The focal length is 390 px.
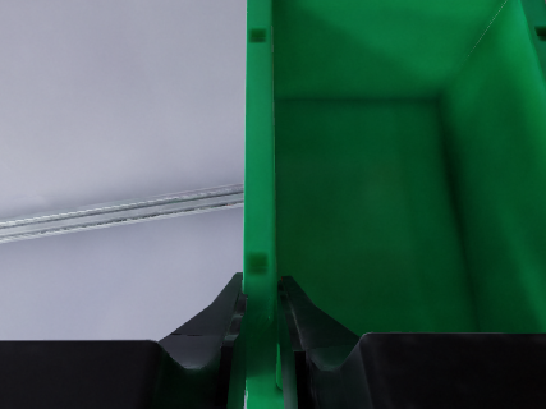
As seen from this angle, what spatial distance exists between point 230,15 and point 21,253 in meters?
0.545

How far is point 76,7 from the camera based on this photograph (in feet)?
1.165

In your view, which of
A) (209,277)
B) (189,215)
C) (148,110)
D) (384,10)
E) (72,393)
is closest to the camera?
(72,393)

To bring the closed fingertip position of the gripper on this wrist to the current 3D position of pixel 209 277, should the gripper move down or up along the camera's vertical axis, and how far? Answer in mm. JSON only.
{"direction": "down", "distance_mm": 101}

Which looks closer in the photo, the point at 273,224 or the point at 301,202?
the point at 273,224

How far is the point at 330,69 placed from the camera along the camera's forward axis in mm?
207

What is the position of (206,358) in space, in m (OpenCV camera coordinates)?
(-0.011, 0.027, 0.068)

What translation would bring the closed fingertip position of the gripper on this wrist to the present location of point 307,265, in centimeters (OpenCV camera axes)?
(2.1, 0.7, 5.4)

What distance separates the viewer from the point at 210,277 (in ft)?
2.172

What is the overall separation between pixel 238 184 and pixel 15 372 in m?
0.674

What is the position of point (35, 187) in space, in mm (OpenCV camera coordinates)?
(-362, -26, 594)

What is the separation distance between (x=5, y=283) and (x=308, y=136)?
64.5 cm

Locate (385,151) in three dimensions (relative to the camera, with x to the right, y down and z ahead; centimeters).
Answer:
(6.2, -2.9, 22.1)

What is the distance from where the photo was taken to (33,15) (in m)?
0.355

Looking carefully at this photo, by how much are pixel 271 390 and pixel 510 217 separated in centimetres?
12.0

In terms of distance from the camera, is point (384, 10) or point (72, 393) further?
point (384, 10)

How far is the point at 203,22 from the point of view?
397 mm

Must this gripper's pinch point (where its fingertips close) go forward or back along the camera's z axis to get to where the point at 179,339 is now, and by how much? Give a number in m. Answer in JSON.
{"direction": "back", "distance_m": 0.062}

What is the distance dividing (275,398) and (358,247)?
0.298ft

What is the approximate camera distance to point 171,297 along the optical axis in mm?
645

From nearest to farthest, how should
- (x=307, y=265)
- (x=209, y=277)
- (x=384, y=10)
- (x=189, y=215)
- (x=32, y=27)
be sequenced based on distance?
(x=384, y=10)
(x=307, y=265)
(x=32, y=27)
(x=209, y=277)
(x=189, y=215)

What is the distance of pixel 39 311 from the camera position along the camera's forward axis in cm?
62.5

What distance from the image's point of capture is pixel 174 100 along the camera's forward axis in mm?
487

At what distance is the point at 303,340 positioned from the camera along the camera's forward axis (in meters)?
0.083

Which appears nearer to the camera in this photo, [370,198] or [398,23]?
[398,23]

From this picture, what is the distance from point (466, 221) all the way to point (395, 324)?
0.208ft

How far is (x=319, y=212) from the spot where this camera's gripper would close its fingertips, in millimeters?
72
